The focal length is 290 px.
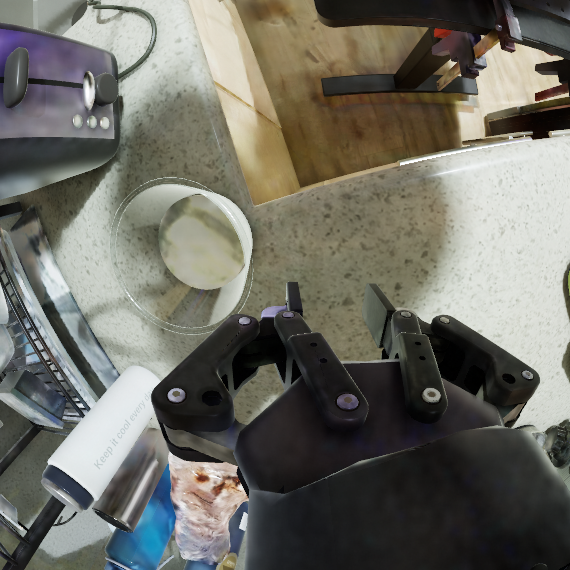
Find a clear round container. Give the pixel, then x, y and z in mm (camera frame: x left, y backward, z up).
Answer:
[194,235], at (86, -265, 47)

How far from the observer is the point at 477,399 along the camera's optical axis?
0.076m

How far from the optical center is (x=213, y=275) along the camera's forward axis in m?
0.279

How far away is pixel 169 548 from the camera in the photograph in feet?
1.469

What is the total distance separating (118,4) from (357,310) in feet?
1.494

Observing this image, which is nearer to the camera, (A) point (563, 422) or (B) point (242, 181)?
(B) point (242, 181)

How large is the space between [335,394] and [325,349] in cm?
2.1

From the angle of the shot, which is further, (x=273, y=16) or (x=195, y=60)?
(x=273, y=16)

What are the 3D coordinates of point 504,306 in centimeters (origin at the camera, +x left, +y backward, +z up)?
(-24.9, -26.5, -2.7)

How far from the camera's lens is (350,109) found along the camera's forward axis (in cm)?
93.0

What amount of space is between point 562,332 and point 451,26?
394 mm

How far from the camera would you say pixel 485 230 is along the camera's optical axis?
238 millimetres

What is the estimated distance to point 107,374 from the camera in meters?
0.392

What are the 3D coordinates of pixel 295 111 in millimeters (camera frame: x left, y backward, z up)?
(-43, -961, 653)

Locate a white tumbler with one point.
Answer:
(88,442)

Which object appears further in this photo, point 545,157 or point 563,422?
point 563,422

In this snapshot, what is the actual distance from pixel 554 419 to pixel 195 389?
23.80 inches

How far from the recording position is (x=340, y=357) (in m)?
0.317

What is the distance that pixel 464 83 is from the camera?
28.96 inches
